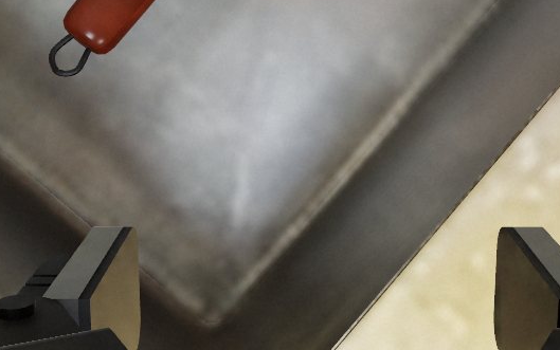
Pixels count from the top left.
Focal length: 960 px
<question>Estimate depth: the surface at (x=121, y=275). Measure in meters.</question>
<answer>0.152m</answer>
<question>Find the distance between the surface at (x=365, y=63) and the camera. Measure in meters.</question>
<answer>0.569m</answer>
<question>Say the depth of the surface at (x=281, y=323). Measure in meters.</question>
<answer>0.443m</answer>
<question>Next, the distance between the surface at (x=121, y=275) and the surface at (x=217, y=42). Measure in meters.</question>
<answer>0.424m</answer>
<question>What distance is the surface at (x=196, y=167) from the camera at? Measure in meters.</question>
<answer>0.567m</answer>
<question>The surface at (x=217, y=42) is how far from the camera? Measure in meters.</question>
<answer>0.565m</answer>
<question>Compute the depth of the surface at (x=119, y=48) in camera coordinates. Measure in meters.</question>
<answer>0.560m</answer>
<question>How far from the camera would you say the surface at (x=195, y=198) is? Measure in meters.</question>
<answer>0.567m</answer>
